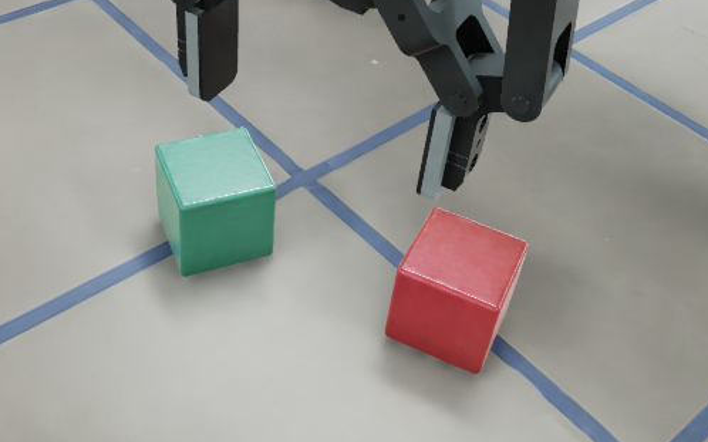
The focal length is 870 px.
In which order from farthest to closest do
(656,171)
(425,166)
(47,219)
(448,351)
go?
(656,171), (47,219), (448,351), (425,166)

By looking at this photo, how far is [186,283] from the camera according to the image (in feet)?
1.446

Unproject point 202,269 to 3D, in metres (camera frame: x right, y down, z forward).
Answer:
(-0.077, 0.024, 0.442)

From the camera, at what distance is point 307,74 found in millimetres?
576

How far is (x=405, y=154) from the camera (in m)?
0.528

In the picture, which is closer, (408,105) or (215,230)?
(215,230)

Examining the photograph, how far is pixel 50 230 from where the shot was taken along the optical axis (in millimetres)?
456

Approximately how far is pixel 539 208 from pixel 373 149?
0.341 ft

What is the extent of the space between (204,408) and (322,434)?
54mm

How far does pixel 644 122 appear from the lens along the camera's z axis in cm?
57.3

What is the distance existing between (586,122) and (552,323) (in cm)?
17.4

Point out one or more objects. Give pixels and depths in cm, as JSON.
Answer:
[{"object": "green block", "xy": [229, 201], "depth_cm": 41.6}, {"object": "red block", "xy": [437, 276], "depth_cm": 39.3}]

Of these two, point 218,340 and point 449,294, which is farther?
point 218,340

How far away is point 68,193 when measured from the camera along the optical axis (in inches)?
18.76

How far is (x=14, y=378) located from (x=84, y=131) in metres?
0.174

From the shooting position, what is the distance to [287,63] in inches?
22.93

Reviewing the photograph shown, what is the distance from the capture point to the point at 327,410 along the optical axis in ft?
1.305

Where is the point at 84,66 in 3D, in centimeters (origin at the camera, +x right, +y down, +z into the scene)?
(-17.5, -10.1, 55.9)
